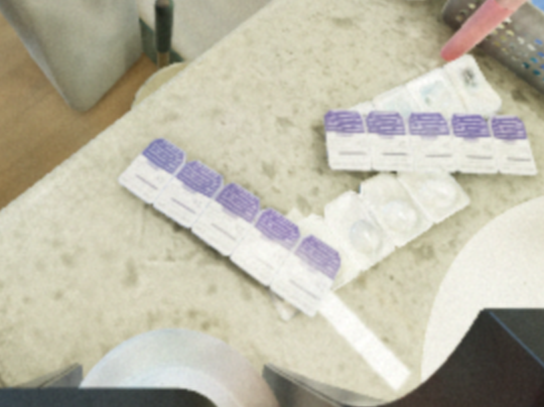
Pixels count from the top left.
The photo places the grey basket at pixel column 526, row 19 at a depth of 12.4 in.
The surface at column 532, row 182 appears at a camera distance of 13.4 in.
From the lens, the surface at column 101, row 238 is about 10.3 in away.
